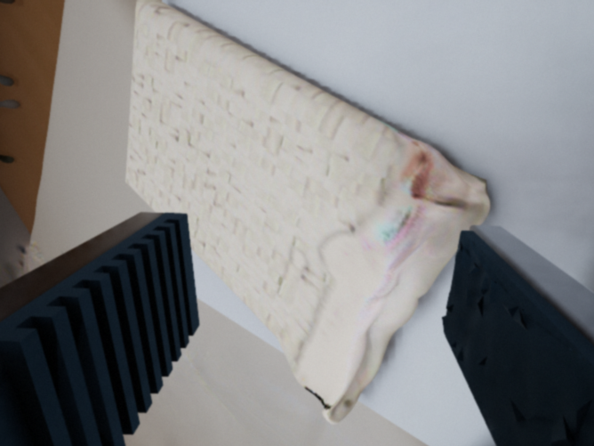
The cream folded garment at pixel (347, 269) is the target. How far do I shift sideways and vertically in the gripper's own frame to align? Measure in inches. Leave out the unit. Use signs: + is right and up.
[0.4, -1.7]
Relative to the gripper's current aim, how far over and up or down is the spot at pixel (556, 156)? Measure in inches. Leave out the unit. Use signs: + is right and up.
[3.5, 0.5]
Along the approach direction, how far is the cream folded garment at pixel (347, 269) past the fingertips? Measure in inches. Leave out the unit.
4.0
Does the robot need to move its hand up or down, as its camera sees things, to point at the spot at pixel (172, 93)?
up
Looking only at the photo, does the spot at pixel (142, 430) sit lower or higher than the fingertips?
lower
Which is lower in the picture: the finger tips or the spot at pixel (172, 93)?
the finger tips
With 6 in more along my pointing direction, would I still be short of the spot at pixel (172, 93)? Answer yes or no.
yes
